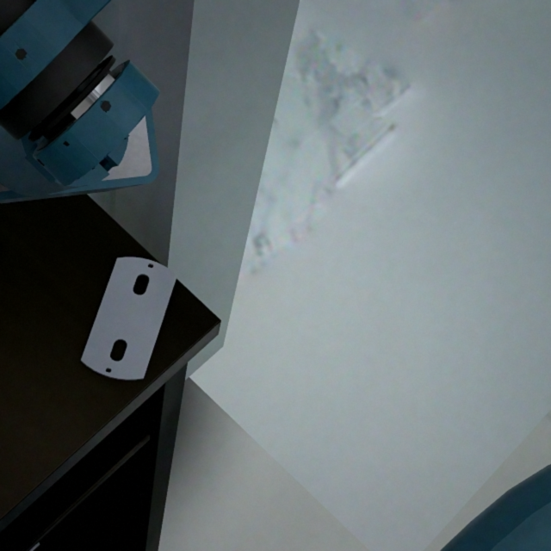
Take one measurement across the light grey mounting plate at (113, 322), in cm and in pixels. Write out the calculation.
Physical size: about 4.3 cm
Edges: (99, 308), (160, 328)
Size in pixels = sqrt((160 - 99)^2 + (328 - 308)^2) = 64 px
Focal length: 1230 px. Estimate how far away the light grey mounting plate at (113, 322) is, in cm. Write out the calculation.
Depth = focal length * physical size / size in pixels = 1230 * 4.3 / 64 = 82.6 cm
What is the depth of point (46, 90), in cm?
46.8
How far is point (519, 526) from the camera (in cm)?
38.4
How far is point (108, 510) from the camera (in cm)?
146.4
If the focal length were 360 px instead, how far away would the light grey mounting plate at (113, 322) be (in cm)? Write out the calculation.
Depth = focal length * physical size / size in pixels = 360 * 4.3 / 64 = 24.2 cm
